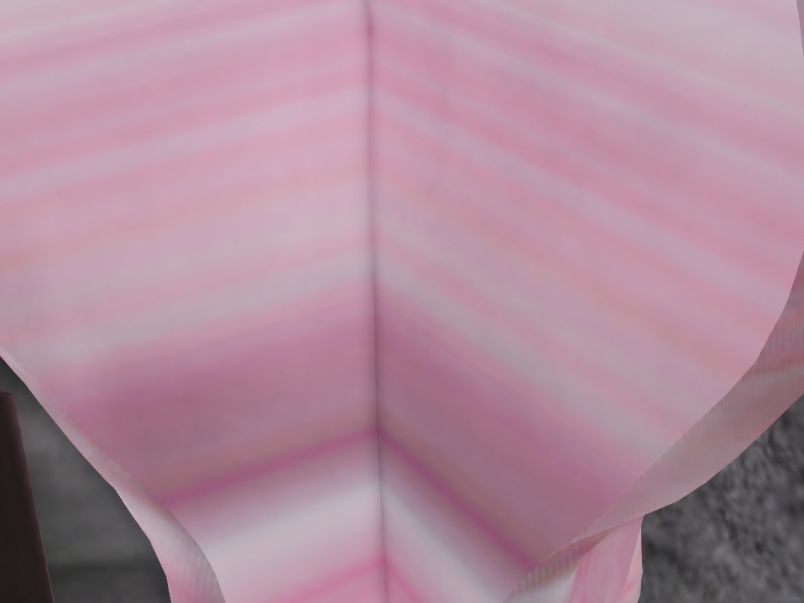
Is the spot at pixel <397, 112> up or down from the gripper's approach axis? Up.
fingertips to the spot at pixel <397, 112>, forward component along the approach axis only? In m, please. 0.014 m forward.
